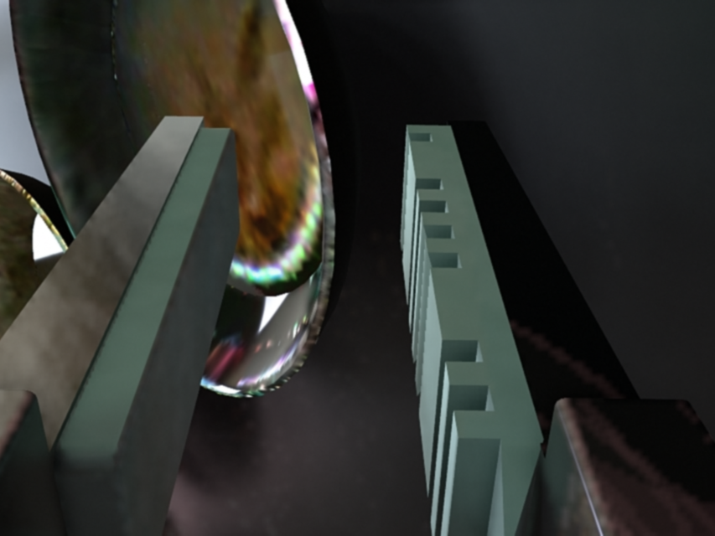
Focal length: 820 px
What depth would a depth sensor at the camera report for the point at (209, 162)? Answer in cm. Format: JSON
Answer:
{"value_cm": 6.8}
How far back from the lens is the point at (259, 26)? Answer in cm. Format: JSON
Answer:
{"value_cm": 11.2}
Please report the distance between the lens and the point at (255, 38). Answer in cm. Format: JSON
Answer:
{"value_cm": 11.4}
